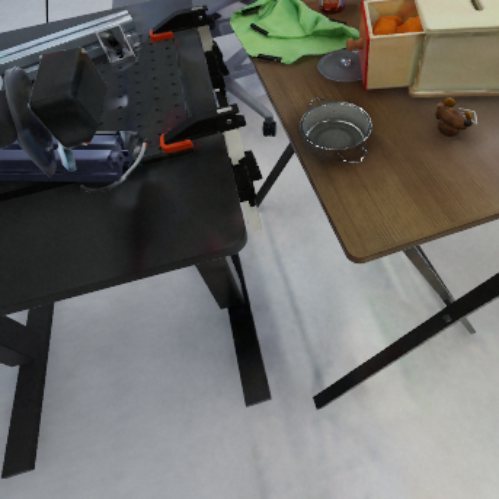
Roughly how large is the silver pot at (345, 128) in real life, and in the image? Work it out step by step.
True size ≈ 9.5 cm
Edges: (299, 125), (367, 136)
Size in the image = √((367 - 299)² + (136 - 125)²) = 69 px
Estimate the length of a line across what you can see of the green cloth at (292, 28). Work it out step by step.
True size ≈ 21.3 cm
Edges: (237, 37), (345, 21)
Size in the image = √((345 - 237)² + (37 - 21)²) = 109 px
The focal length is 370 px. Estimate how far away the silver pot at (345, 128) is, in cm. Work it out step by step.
Distance from the camera = focal length × true size / size in the image = 370 × 9.5 / 69 = 50.9 cm
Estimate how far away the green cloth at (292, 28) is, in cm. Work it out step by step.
Distance from the camera = focal length × true size / size in the image = 370 × 21.3 / 109 = 72.3 cm
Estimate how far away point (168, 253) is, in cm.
37.4
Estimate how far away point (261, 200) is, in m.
1.316
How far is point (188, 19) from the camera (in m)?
0.600
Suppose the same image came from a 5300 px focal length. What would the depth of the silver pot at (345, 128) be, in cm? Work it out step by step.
Distance from the camera = focal length × true size / size in the image = 5300 × 9.5 / 69 = 729.7 cm
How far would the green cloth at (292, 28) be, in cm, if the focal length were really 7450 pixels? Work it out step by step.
Distance from the camera = focal length × true size / size in the image = 7450 × 21.3 / 109 = 1455.8 cm
